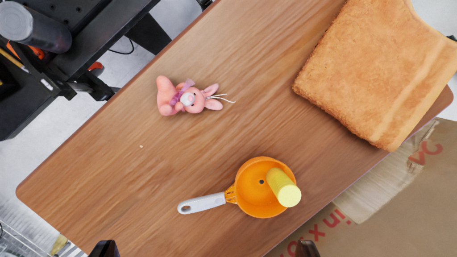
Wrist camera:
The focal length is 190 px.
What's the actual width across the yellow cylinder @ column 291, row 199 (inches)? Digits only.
1

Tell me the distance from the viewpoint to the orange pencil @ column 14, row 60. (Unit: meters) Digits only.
0.29

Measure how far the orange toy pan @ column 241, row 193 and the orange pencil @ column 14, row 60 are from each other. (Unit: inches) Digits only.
16

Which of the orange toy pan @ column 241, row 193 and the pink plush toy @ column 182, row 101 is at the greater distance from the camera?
orange toy pan

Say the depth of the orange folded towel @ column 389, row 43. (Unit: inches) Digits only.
10

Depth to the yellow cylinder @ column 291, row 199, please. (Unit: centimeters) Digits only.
23

